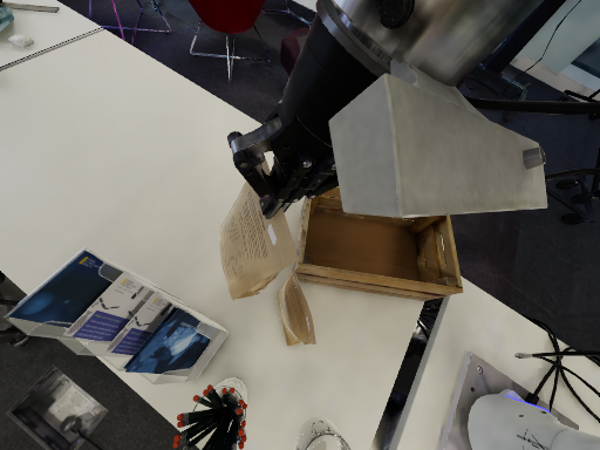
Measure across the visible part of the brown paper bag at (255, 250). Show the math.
Actual size ≈ 12.8 cm
Endpoints: (238, 195), (267, 285)
Size in pixels = √((267 − 238)² + (285 − 195)²) = 95 px
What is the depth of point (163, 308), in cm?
39.2
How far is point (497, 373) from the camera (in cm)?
51.7
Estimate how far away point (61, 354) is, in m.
1.035
